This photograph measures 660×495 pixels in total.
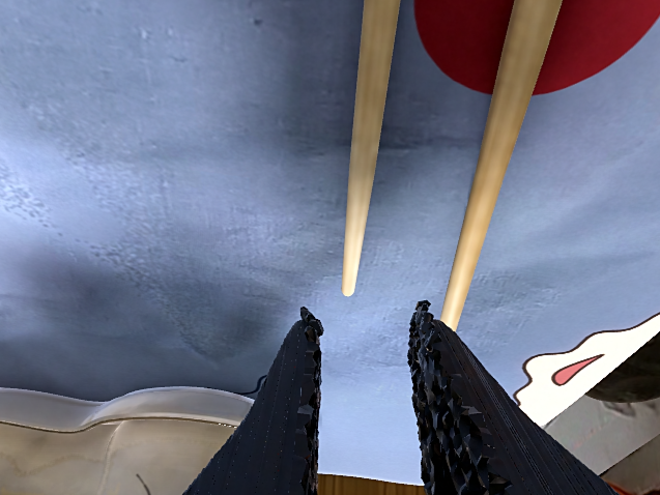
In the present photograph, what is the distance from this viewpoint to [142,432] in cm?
21.3

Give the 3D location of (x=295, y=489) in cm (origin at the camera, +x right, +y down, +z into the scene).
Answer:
(-0.4, 2.6, 6.1)

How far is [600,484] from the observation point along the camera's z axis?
0.207 feet

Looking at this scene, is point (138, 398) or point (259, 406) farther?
point (138, 398)

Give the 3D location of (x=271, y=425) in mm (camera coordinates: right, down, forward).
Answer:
(-8, 23, 73)

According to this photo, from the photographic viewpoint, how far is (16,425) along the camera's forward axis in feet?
0.720

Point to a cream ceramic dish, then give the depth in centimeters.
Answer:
(195,403), 21.3 centimeters

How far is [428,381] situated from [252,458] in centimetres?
3.9

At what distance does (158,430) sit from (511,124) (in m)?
0.171

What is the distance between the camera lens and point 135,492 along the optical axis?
195mm

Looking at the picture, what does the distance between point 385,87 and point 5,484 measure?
8.14 inches

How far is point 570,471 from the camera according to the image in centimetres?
6.5

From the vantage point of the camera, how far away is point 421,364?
0.338 feet

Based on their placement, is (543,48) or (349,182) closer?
(543,48)

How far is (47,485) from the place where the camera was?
208 millimetres

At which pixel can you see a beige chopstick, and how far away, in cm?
[382, 4], 9.3 cm

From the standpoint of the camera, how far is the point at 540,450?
0.068m

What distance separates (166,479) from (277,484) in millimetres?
154

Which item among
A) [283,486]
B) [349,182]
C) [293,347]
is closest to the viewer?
[283,486]
